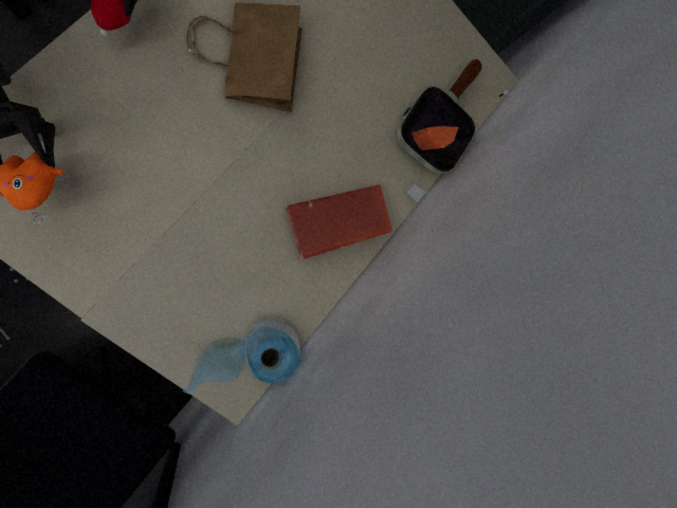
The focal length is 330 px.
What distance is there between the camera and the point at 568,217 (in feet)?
1.29

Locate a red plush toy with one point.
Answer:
(114,11)

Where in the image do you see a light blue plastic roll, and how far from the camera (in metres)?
(275,337), 0.721 metres

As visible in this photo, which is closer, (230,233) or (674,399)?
(674,399)

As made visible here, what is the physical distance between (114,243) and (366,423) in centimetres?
62.1

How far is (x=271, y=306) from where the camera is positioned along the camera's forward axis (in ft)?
2.56

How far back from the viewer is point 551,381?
27.1cm

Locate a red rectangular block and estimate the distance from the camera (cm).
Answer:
(316, 221), 75.5 cm

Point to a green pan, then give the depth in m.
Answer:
(437, 111), 0.871 m

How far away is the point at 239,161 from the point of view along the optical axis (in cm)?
75.8

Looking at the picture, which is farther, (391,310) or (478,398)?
(391,310)

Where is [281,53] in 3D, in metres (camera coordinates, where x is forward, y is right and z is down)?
(0.719, -0.123, -0.436)

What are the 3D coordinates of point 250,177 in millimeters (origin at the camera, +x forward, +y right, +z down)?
(765, -205, -178)

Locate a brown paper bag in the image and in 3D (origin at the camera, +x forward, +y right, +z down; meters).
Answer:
(260, 35), at (0.725, -0.171, -0.479)

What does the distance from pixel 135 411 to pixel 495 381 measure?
3.426ft

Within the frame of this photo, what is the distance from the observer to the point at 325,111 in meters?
0.81

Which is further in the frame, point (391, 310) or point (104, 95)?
point (104, 95)

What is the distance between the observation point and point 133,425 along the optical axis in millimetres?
944

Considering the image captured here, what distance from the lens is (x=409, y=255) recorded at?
0.68 metres

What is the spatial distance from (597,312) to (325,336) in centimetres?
53.3

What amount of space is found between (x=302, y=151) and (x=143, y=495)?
3.129ft

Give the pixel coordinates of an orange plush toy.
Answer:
[25,189]

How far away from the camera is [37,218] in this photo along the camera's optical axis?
655mm
